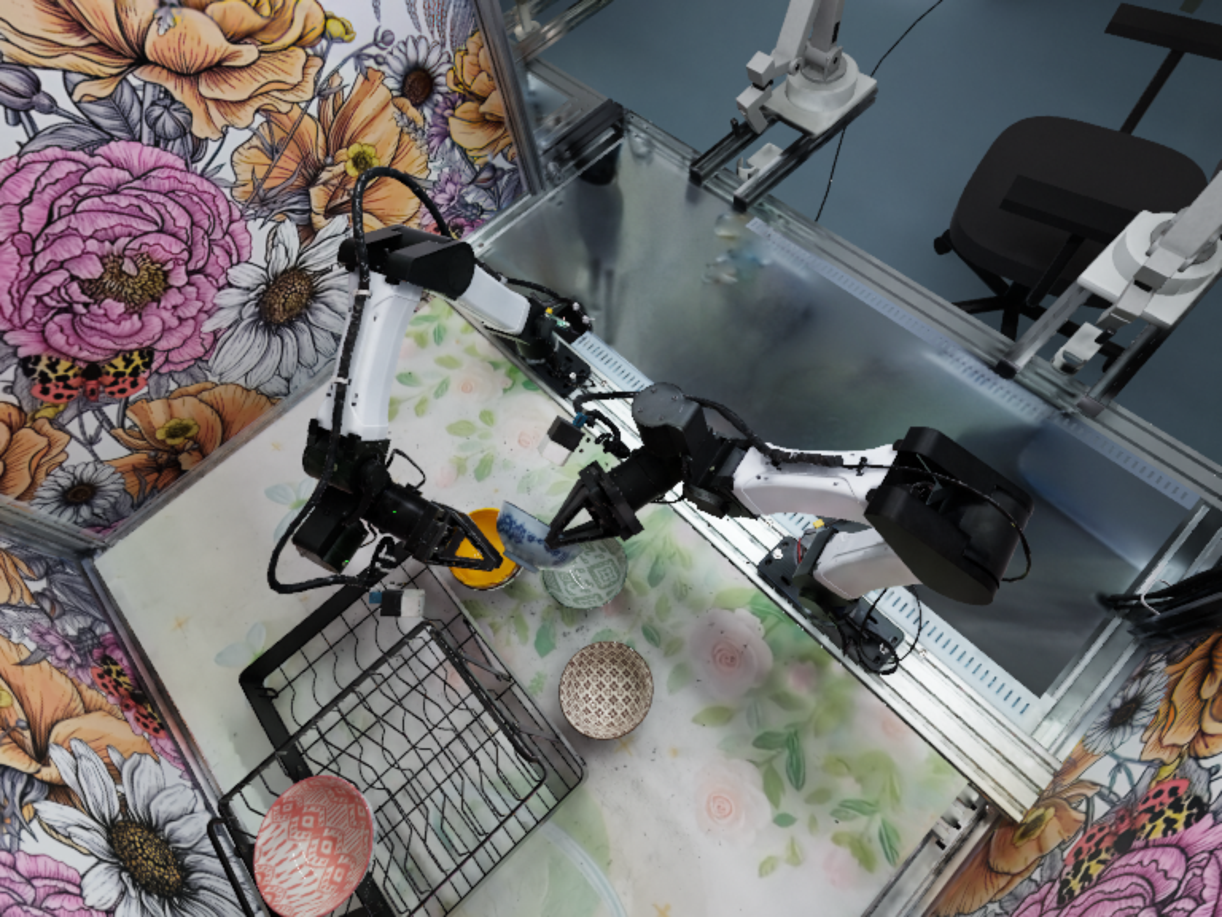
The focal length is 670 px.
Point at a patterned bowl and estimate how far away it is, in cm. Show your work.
Location: (304, 828)
Endpoints: (254, 846), (377, 846)
Span in pixels = 377 - 254 = 123 px
True span ~ 12.1 cm
Depth = focal length * true span / span in pixels = 670 * 12.1 / 123 = 65.9 cm
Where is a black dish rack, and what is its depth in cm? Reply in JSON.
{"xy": [320, 621], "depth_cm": 93.3}
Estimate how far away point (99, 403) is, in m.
0.993
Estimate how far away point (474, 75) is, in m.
1.080
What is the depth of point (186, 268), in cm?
95.6
